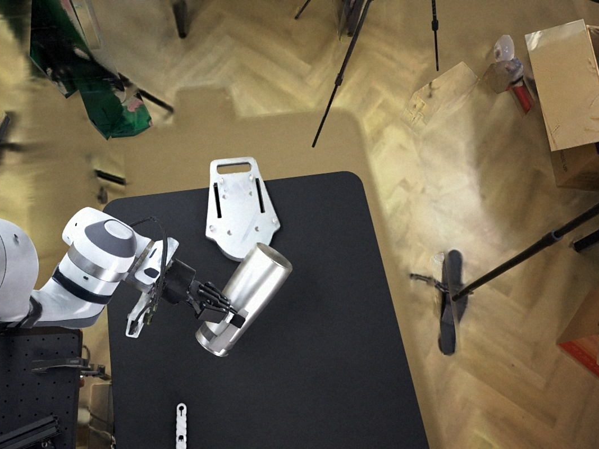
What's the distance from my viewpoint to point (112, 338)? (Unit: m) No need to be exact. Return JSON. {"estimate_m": 1.2}
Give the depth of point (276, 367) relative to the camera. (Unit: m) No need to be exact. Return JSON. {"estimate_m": 1.2}
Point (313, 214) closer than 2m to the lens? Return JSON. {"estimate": true}
